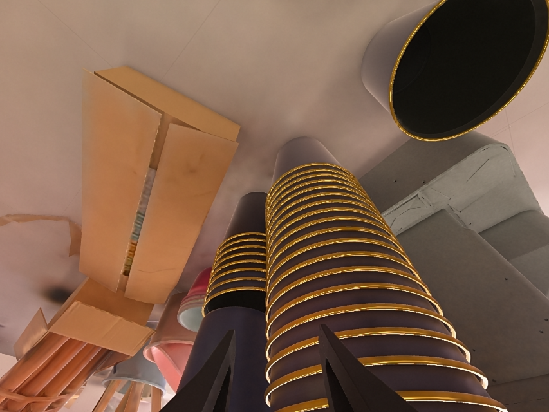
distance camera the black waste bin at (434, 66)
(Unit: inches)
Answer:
Depth: 22.8in.
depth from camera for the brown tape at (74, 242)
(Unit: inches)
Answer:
I'd estimate 38.5in.
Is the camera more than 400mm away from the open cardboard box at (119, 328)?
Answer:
Yep
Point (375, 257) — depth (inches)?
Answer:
Estimated at 11.5in.
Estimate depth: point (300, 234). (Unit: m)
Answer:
0.347m, roughly.
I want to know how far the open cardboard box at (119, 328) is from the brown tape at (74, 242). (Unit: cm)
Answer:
I get 46.1cm.
